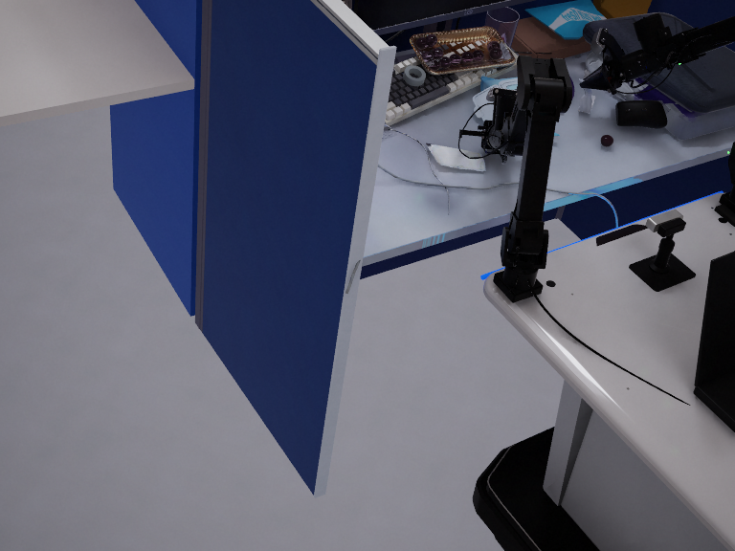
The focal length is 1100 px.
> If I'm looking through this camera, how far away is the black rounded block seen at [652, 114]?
That's 252 centimetres.
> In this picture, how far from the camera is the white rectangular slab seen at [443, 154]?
That's 235 centimetres.
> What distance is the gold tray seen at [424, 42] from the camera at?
About 254 centimetres.
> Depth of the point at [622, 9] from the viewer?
286 centimetres or so.
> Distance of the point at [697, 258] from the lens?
About 222 centimetres.
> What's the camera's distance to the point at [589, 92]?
252 centimetres from the camera.
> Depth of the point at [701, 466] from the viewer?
181 centimetres or so.
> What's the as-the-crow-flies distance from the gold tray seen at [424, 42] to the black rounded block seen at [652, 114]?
Approximately 54 centimetres.
